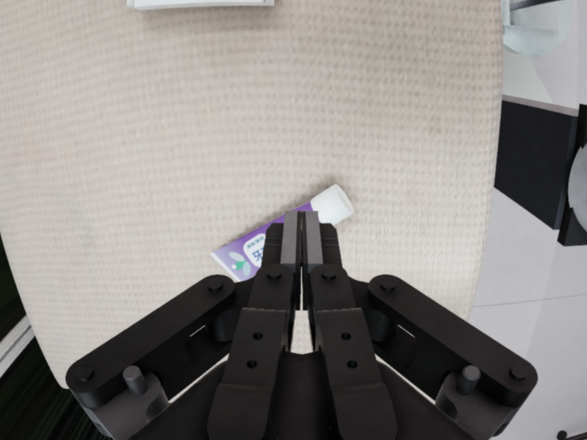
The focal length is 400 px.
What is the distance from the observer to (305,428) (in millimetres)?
81

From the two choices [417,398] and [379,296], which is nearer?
[417,398]

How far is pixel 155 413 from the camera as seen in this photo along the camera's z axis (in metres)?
0.09

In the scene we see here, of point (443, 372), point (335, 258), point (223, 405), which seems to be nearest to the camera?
point (223, 405)

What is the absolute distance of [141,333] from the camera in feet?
0.34

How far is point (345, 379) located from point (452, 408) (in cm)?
3.3

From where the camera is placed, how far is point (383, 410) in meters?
0.07

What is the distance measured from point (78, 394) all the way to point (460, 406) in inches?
3.80

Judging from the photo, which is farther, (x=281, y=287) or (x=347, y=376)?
(x=281, y=287)

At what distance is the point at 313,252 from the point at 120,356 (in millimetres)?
72

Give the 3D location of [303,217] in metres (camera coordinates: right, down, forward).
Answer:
(0.004, -0.001, 0.156)

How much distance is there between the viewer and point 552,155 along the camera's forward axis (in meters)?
0.41

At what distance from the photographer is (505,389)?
0.09m

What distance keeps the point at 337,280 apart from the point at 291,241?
0.089ft

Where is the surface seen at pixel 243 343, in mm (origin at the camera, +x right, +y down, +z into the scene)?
(-12, 31, 95)

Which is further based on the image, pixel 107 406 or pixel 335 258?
pixel 335 258

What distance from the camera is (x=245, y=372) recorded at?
0.09 metres

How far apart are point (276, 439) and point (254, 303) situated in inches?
1.75

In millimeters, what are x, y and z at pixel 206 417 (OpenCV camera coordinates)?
(-20, 45, 83)

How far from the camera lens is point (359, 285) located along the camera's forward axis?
0.13 meters

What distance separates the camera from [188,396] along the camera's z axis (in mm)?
88

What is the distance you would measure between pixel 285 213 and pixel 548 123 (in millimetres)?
428

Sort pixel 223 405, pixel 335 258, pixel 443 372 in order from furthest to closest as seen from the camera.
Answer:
pixel 335 258 → pixel 443 372 → pixel 223 405
